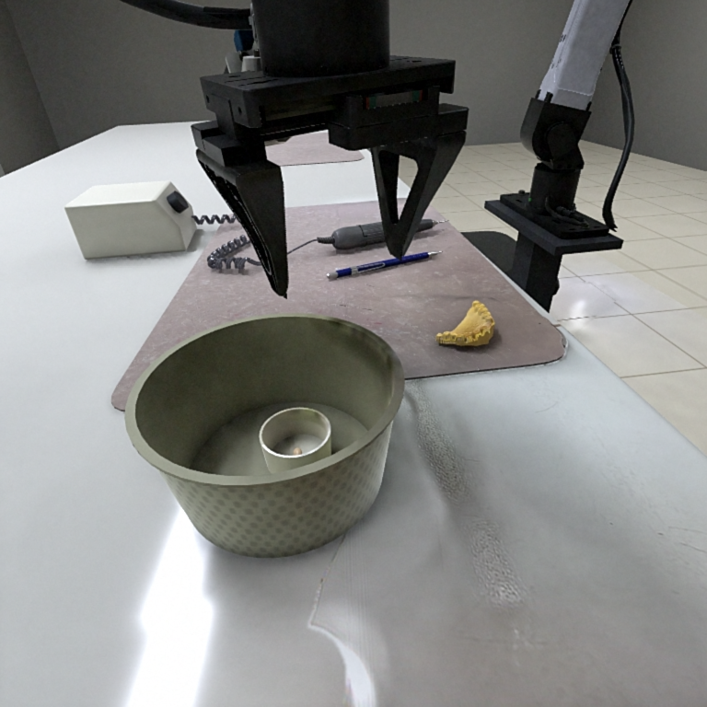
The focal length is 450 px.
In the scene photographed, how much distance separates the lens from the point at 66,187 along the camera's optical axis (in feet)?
3.290

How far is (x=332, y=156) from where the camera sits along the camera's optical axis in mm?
1195

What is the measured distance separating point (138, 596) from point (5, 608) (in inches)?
2.56

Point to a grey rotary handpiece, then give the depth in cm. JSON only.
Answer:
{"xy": [348, 237], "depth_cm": 58.9}

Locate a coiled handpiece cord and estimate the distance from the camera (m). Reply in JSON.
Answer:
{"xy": [219, 252], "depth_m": 0.599}

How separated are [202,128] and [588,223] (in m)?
0.567

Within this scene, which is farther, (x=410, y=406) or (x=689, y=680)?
(x=410, y=406)

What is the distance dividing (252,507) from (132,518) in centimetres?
10.6

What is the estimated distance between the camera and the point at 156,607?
0.219 metres

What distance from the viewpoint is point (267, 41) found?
0.587 feet

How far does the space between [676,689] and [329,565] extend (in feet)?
0.514

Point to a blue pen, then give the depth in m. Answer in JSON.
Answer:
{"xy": [338, 274], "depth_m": 0.527}

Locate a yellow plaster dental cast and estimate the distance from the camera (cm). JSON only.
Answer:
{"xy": [473, 326], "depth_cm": 40.9}

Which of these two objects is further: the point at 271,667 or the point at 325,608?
the point at 325,608

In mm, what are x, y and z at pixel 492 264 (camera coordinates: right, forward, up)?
(173, 556, 111)

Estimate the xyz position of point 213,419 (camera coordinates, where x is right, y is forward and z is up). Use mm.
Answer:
(-99, 313, -46)

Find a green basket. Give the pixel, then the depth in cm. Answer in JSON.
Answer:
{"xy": [204, 469], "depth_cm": 28.8}

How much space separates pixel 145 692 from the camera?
0.621 ft

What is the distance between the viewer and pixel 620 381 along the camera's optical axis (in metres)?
0.353

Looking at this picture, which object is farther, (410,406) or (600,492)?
(410,406)

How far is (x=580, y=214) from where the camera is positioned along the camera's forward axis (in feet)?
2.091

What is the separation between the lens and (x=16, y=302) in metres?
0.513
